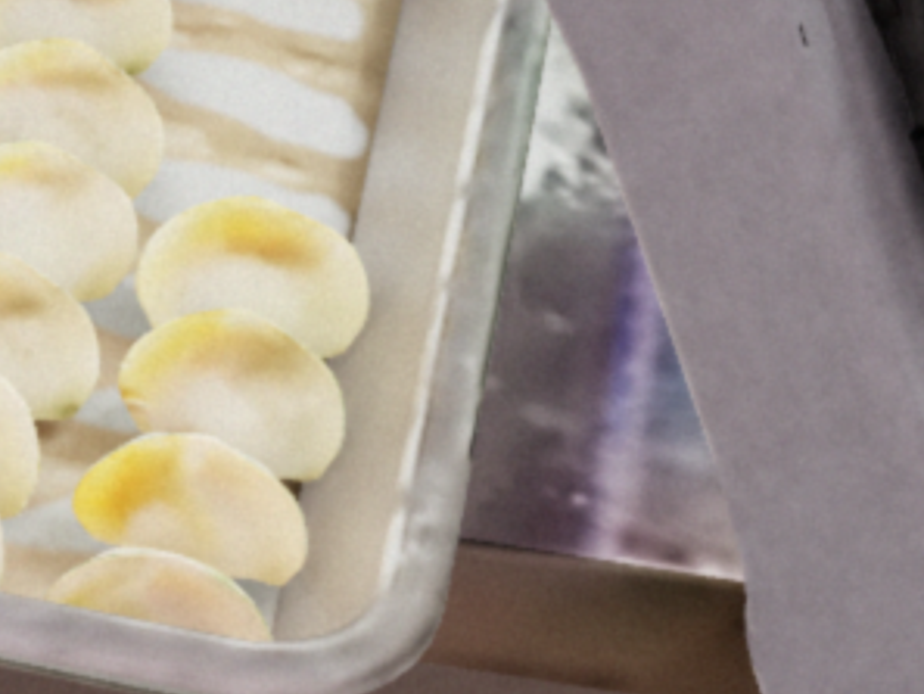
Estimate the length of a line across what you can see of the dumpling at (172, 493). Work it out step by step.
True span ≈ 4.8 cm
Edges: (87, 471), (304, 528)
Apparent span = √((304 − 87)² + (528 − 471)²) = 224 px
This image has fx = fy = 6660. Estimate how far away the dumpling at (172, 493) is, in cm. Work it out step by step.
Depth = focal length × true span ÷ apparent span = 6660 × 4.8 ÷ 224 = 142.7 cm
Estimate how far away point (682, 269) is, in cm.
119.2
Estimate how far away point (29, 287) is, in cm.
146.2
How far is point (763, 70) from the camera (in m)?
1.152
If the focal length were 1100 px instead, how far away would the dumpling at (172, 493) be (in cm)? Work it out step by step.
Depth = focal length × true span ÷ apparent span = 1100 × 4.8 ÷ 224 = 23.6 cm
